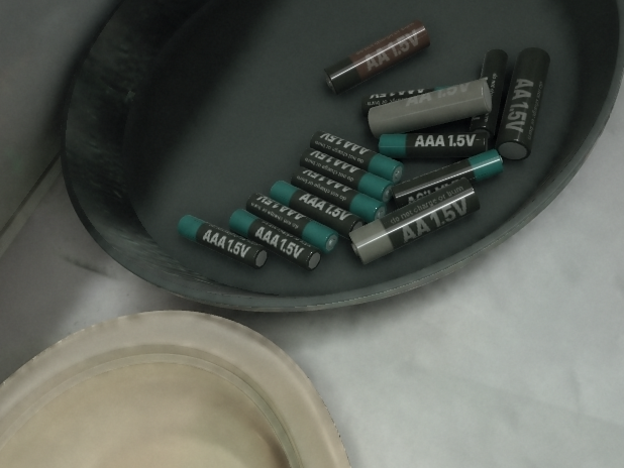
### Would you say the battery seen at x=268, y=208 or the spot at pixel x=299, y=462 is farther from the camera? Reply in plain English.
Comparing the spot at pixel x=299, y=462 and the battery seen at x=268, y=208, the more distant object is the battery seen at x=268, y=208.

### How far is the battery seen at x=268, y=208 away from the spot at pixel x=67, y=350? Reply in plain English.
A string stretched from the battery seen at x=268, y=208 to the spot at pixel x=67, y=350 would measure 9.6 cm.

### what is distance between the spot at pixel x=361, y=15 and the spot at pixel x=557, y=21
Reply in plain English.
The vector from the spot at pixel x=361, y=15 to the spot at pixel x=557, y=21 has a length of 9.6 cm.

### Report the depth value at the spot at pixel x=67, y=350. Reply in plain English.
The spot at pixel x=67, y=350 has a depth from the camera of 24.0 cm.

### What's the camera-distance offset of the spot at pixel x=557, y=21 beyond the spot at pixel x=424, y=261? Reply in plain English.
How much farther the spot at pixel x=557, y=21 is than the spot at pixel x=424, y=261 from the camera: 4.1 cm.

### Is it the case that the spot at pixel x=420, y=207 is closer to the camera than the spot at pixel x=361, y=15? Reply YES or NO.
YES

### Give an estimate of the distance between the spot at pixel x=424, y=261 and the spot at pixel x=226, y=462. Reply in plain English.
The spot at pixel x=226, y=462 lies at a distance from the spot at pixel x=424, y=261 of about 10.5 cm.

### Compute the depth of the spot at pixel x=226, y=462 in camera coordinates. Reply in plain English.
The spot at pixel x=226, y=462 sits 23.4 cm from the camera.

